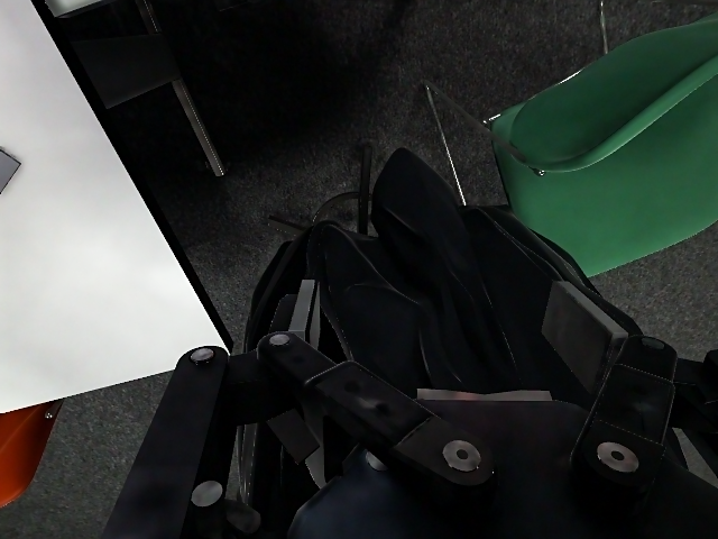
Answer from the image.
How long would a straight line from the green chair at [643, 136] to the surface at [453, 37] be? (Unit: mm) Digits only.

524

Work out how far the green chair at [643, 136] is from the camera's viewpoint. (Unit: mm) Digits only.

809

What's the depth of the dark coat stand at [361, 216] in this frame? (Unit: mm) Digits only.

1139

Range to the surface at [235, 163]? (Unit: mm) Digits only.

1180

